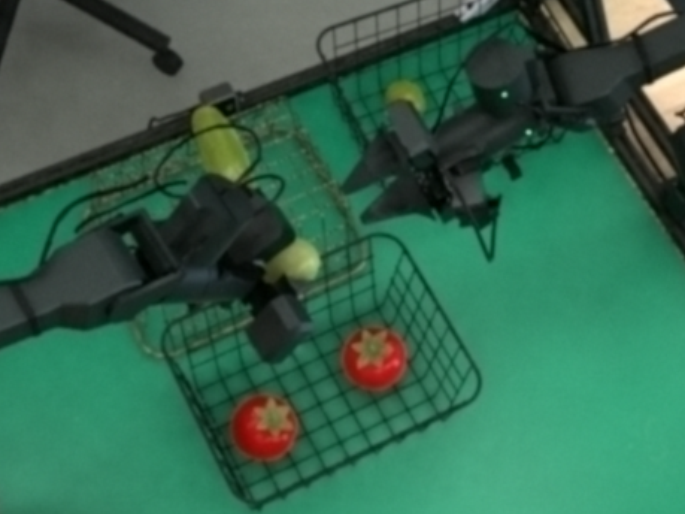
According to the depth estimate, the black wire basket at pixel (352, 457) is 1.4 m from the camera.
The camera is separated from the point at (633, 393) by 1.6 m.
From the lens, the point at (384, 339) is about 1.6 m away.
